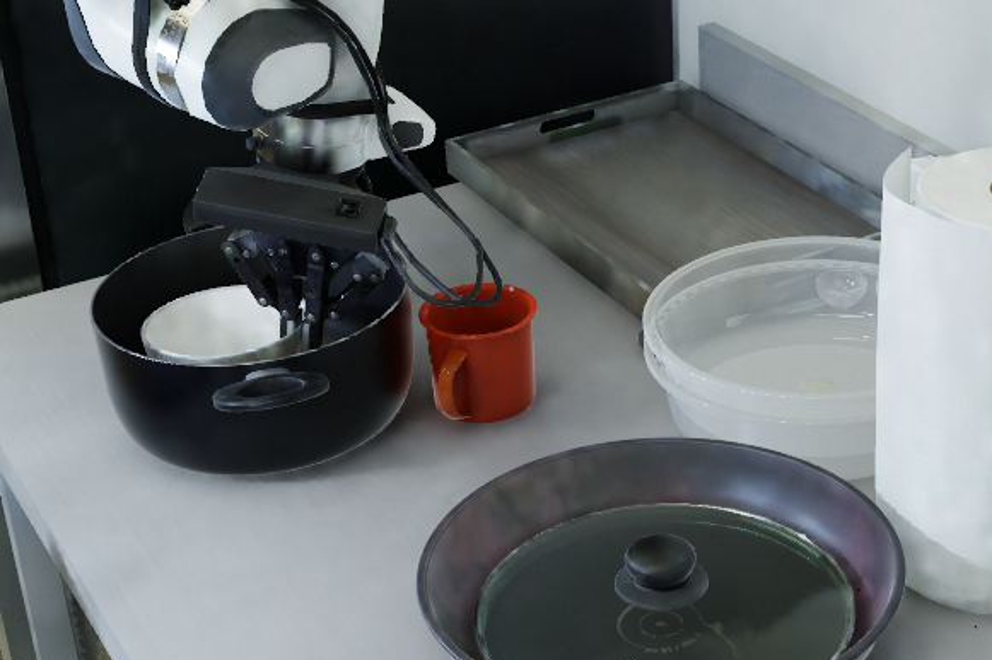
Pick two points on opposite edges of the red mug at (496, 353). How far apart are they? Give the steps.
Physical size ~ 8.0 cm
Edge pixels: (430, 366), (532, 346)
Size in the image = sqrt((532 - 430)**2 + (366 - 346)**2) = 104 px
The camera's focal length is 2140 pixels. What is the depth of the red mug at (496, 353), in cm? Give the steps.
Distance from the camera = focal length * physical size / size in the image = 2140 * 8.0 / 104 = 164.6 cm
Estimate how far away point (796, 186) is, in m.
1.988
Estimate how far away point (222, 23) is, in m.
1.397
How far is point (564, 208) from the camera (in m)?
1.976
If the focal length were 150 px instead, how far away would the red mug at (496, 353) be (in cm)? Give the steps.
Distance from the camera = focal length * physical size / size in the image = 150 * 8.0 / 104 = 11.5 cm
